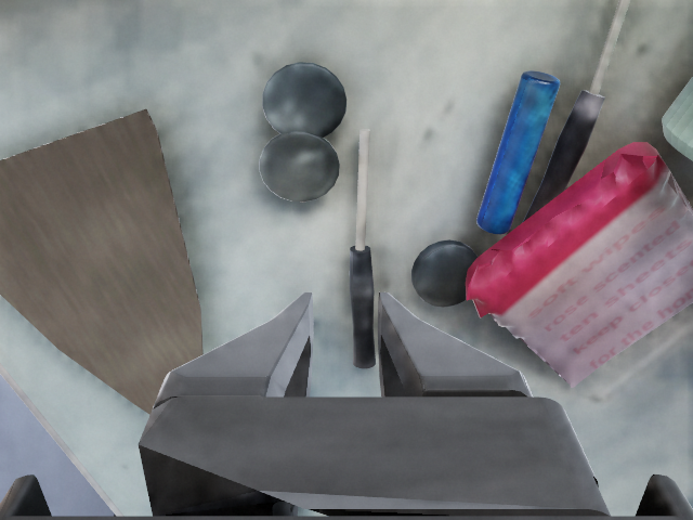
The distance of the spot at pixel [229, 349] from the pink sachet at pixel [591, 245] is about 9.9 centimeters.
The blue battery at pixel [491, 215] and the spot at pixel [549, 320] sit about 4.0 centimeters from each other.
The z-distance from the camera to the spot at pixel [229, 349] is 11.6 centimeters.
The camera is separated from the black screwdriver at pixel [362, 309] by 17.7 centimeters.
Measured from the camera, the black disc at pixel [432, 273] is 17.3 centimeters away.
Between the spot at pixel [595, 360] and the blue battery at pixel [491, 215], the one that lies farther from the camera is the spot at pixel [595, 360].
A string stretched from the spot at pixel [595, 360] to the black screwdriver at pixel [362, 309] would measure 8.1 centimeters.
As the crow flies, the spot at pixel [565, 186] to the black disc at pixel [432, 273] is 4.5 centimeters.
